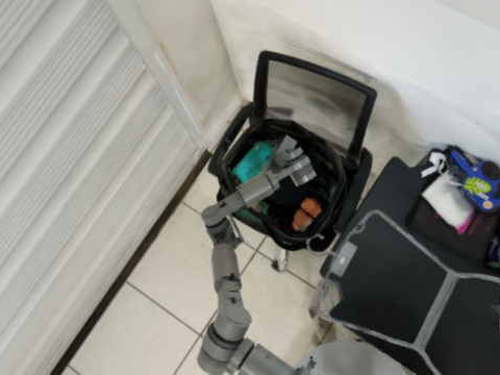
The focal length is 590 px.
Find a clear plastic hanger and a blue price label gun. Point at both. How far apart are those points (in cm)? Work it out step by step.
Clear plastic hanger: at (346, 254), depth ≈ 193.6 cm
Blue price label gun: at (483, 195), depth ≈ 187.6 cm
Gap across the image ≈ 47.0 cm
Depth gap = 193.6 - 187.6 = 6.0 cm
Total distance = √(gap across the image² + depth gap²) = √(47.0² + 6.0²) = 47.4 cm
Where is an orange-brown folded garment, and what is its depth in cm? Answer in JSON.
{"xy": [300, 214], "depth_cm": 208.9}
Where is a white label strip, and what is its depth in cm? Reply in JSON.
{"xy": [435, 157], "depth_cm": 195.8}
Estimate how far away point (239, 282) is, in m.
1.549
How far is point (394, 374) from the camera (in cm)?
219.2
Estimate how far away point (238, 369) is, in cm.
146.1
